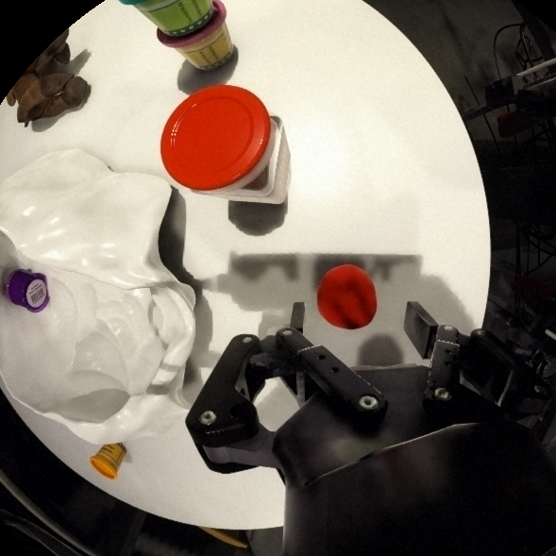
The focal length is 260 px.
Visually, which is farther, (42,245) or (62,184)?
(62,184)

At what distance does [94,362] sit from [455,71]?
1411 mm

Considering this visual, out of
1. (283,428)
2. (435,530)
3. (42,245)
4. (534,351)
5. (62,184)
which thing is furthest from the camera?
(534,351)

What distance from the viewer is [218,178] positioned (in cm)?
8.6

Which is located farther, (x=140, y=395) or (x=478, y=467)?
(x=140, y=395)

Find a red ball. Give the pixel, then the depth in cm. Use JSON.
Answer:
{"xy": [342, 294], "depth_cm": 15.8}

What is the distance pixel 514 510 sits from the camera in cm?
1.3

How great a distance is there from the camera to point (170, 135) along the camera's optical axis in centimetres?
8.3

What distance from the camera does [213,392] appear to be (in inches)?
3.17

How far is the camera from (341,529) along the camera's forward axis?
0.084 feet

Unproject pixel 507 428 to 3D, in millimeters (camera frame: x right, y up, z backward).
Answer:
(43, -27, -28)

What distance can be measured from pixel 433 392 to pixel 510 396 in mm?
38

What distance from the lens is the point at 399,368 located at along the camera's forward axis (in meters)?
0.087

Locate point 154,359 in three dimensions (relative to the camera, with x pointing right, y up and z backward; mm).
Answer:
(-121, -73, -219)

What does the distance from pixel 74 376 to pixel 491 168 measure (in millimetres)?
1346

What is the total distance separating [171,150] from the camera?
0.085 metres

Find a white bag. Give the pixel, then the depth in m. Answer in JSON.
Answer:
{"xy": [83, 362], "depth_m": 0.237}

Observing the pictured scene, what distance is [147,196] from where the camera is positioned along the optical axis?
165 mm

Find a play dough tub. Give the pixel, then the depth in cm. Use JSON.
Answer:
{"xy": [106, 453], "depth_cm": 25.8}

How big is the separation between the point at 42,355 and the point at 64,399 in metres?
0.073
